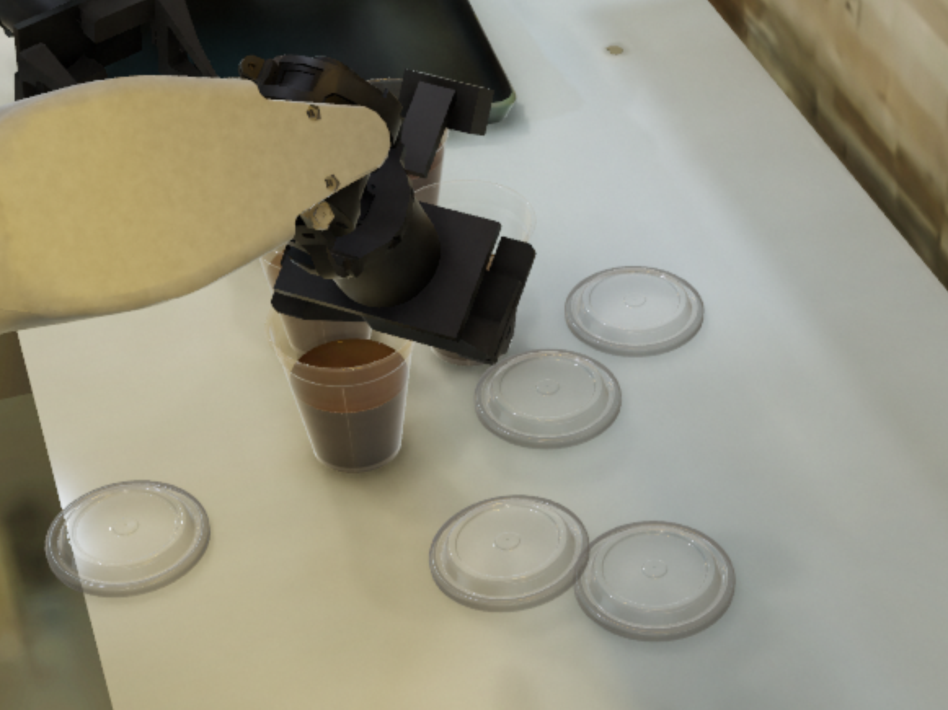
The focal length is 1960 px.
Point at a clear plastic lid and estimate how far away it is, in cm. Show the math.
Pixel: (514, 576)
Endpoints: (429, 553), (589, 553)
Size in pixels = 589 - 429 = 160 px
Real size: about 9.4 cm
Distance from the camera = focal length * real size / size in pixels = 1960 * 9.4 / 160 = 115.2 cm
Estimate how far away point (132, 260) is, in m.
0.783
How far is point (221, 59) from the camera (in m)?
1.544
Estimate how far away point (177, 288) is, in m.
0.796
